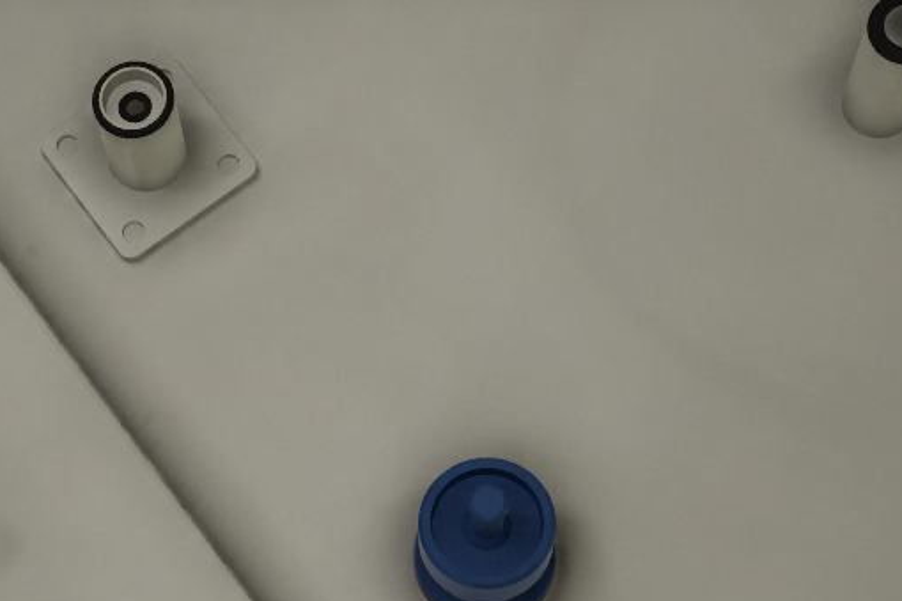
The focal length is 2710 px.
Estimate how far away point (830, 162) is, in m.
0.280
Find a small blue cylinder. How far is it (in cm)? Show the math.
Pixel: (498, 539)
Endpoints: (414, 542), (555, 542)
Size in the image = 555 − 414 = 141 px
Real size ≈ 1.4 cm
Depth = focal length × real size / size in the image = 2710 × 1.4 / 141 = 26.9 cm
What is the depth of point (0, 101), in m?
0.294
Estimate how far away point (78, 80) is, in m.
0.294
